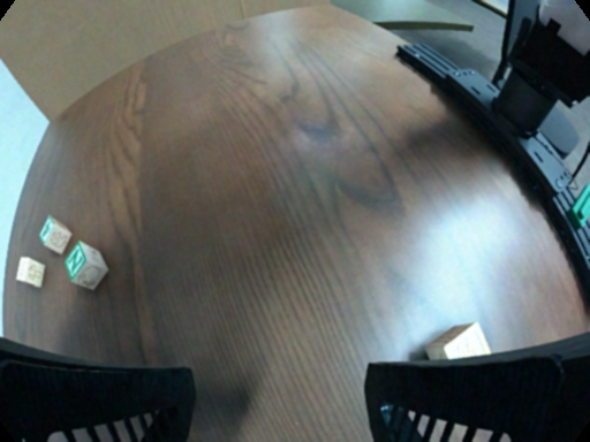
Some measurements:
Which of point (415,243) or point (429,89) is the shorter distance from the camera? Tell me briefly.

That's point (415,243).

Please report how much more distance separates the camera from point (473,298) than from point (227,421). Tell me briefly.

Something like 0.021 m.

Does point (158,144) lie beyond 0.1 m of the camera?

yes

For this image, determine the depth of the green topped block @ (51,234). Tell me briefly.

0.179 m from the camera.

